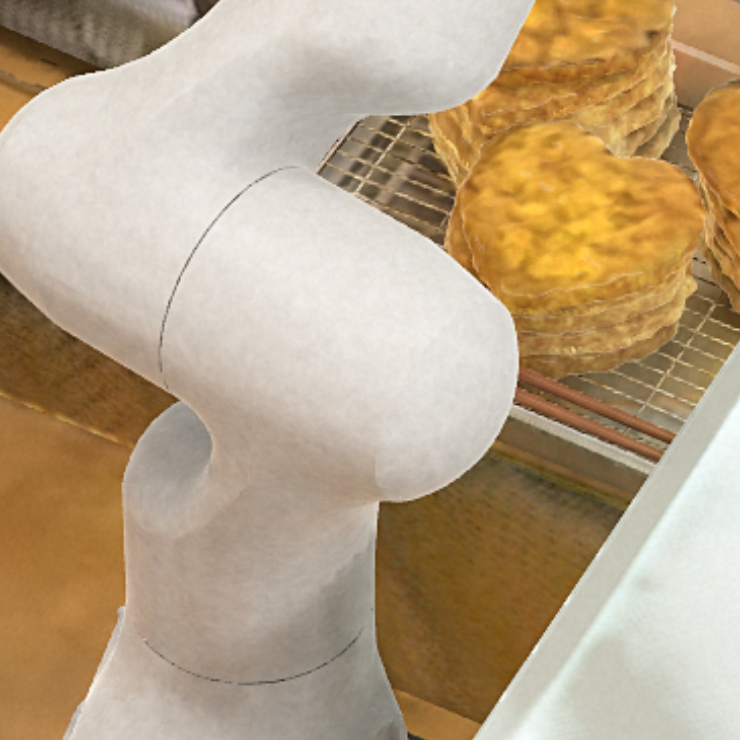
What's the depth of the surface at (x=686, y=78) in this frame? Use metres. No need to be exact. 3.1
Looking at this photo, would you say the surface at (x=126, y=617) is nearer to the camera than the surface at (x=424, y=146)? Yes
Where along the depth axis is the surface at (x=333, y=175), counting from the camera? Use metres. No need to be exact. 3.1
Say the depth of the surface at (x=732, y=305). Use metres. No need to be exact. 3.0
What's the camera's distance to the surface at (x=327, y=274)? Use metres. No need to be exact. 2.3
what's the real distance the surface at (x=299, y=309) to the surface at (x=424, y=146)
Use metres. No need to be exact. 0.8
